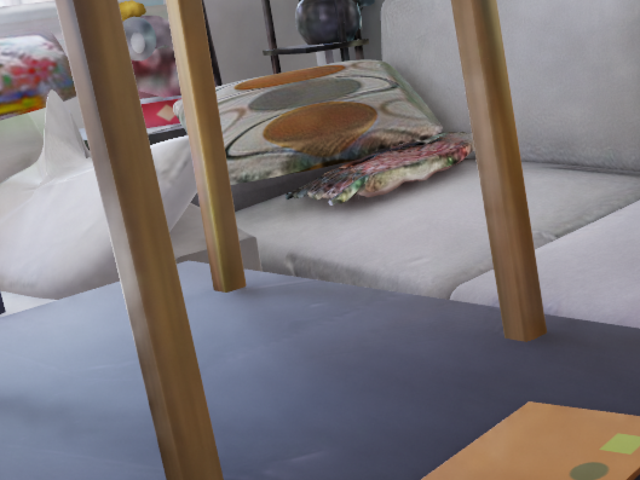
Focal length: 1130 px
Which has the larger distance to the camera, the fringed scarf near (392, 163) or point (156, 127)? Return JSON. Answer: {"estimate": "point (156, 127)"}
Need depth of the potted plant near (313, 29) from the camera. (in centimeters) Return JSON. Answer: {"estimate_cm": 294}
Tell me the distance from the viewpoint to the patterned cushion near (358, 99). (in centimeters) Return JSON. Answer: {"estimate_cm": 234}
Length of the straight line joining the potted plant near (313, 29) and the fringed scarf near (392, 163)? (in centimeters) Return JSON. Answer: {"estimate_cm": 87}
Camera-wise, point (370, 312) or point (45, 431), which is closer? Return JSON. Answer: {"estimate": "point (45, 431)"}
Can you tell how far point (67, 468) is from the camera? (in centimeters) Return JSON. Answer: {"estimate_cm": 103}
